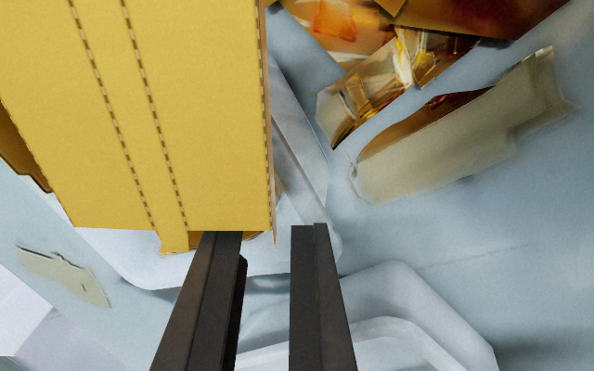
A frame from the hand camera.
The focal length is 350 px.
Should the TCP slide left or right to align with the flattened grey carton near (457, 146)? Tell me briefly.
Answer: right
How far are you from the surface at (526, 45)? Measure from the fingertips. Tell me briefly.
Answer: 21.0cm, roughly.
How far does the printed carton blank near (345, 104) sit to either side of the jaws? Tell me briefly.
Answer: 4.7cm right, roughly.
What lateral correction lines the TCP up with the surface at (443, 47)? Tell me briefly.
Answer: Should be 10.2cm right.
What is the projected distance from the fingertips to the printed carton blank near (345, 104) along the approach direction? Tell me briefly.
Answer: Around 16.5cm to go.
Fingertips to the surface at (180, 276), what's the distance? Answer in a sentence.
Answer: It measures 23.1cm.
